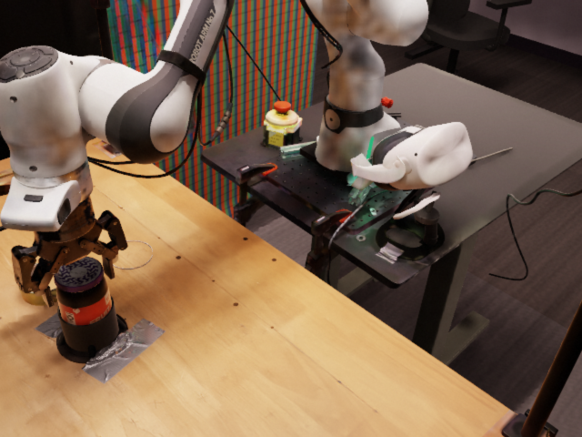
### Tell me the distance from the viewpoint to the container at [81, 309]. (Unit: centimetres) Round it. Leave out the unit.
84

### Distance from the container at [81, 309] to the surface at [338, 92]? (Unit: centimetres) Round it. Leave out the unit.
66

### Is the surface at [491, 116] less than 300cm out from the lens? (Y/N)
Y.

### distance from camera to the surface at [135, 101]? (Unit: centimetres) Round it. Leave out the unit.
66

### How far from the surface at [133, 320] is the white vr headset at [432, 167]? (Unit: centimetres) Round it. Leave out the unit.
57

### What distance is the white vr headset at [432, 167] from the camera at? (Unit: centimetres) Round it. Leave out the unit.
105

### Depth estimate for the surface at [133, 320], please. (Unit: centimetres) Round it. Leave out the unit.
96

